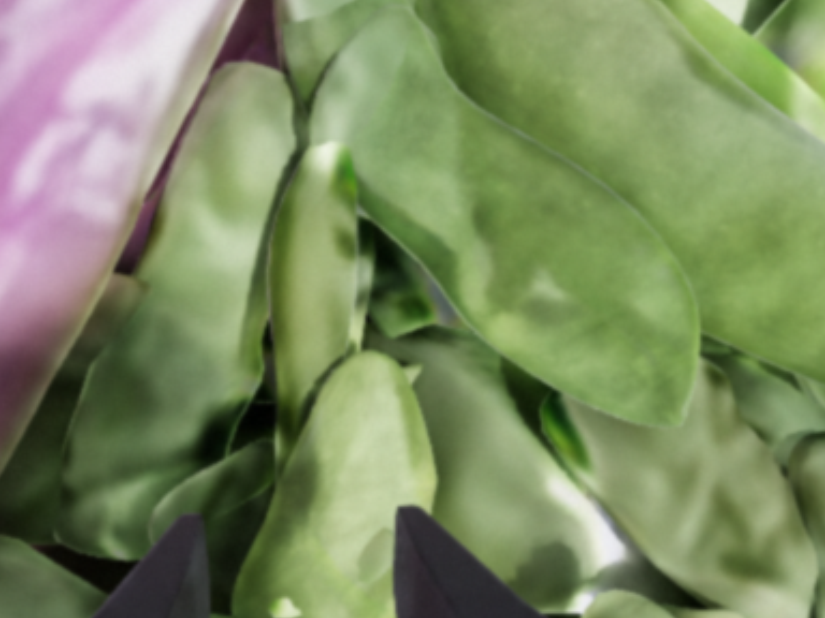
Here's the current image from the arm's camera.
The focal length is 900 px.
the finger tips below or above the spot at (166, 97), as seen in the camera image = Below
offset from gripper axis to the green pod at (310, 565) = Right: 0.2 cm; down: 2.5 cm
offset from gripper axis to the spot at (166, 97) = Left: 1.8 cm; up: 4.7 cm
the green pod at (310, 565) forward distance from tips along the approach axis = 2.3 cm
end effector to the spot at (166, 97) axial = 4.8 cm
